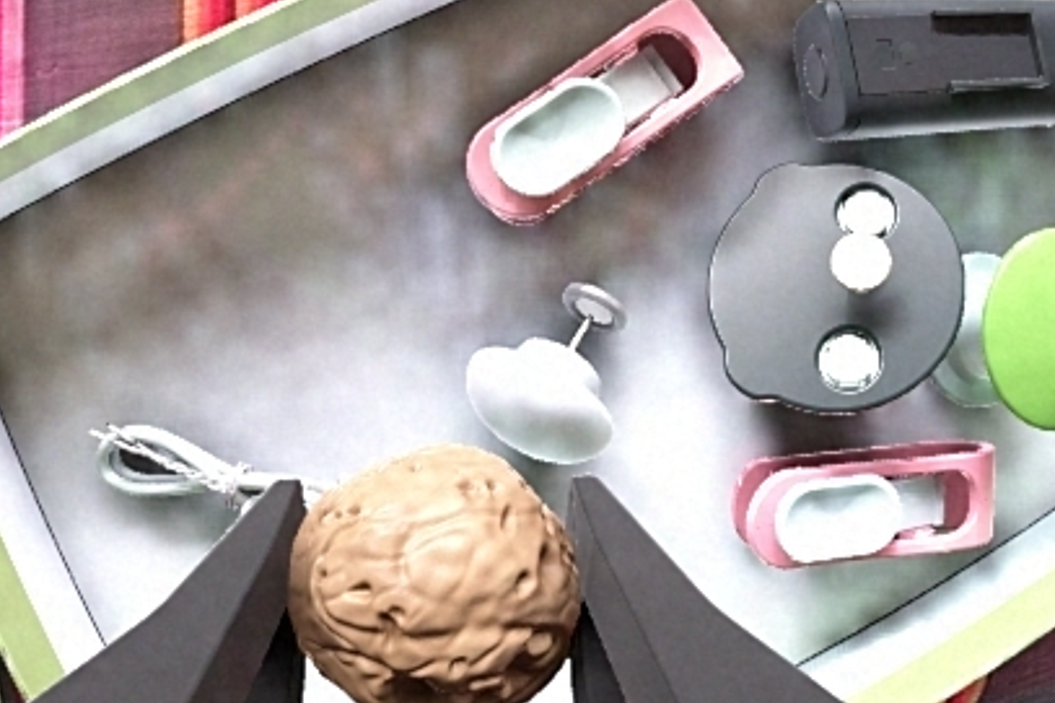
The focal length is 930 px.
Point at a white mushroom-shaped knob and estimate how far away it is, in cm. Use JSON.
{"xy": [571, 421], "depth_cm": 14.2}
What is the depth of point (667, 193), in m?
0.17
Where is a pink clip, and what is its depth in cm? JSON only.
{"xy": [841, 517], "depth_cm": 14.6}
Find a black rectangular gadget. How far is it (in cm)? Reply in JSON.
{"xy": [973, 71], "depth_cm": 14.4}
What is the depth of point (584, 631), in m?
0.10
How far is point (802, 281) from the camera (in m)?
0.15
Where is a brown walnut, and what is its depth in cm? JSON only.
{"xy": [416, 566], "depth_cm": 8.7}
